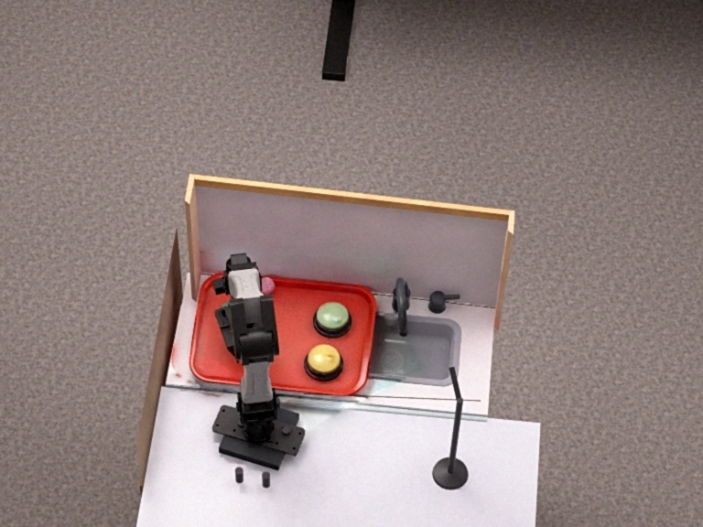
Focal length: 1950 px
Input: I'd like the distance from the camera to the spot at pixel 63,252. In m, please. Answer in a sentence.
Output: From the viewpoint of this photo, the spot at pixel 63,252 is 5.51 meters away.
Input: camera to the table located at 475,393 distance pls
In m, please. Answer in a sentence.
Output: In camera coordinates, the table located at 475,393 has a depth of 4.42 meters.
Input: distance camera the green button located at 334,319
In m, please. Answer in a sentence.
Output: Measured from the camera, the green button located at 334,319 is 4.47 meters away.
Input: What's the distance to the tap knob located at 435,307 from the camera position? In m, please. Answer in a sentence.
Output: Looking through the camera, the tap knob located at 435,307 is about 4.52 meters away.
Input: Identify whichever of the spot at pixel 36,56 and the yellow button located at 327,367 lies farther from the camera. Answer in a sentence.
Output: Between the spot at pixel 36,56 and the yellow button located at 327,367, the greater distance from the camera belongs to the spot at pixel 36,56.
Input: how much farther is the spot at pixel 144,193 compared to the spot at pixel 467,392
In m, please. Answer in a sentence.
Output: How much farther the spot at pixel 144,193 is than the spot at pixel 467,392 from the camera: 1.21 meters.
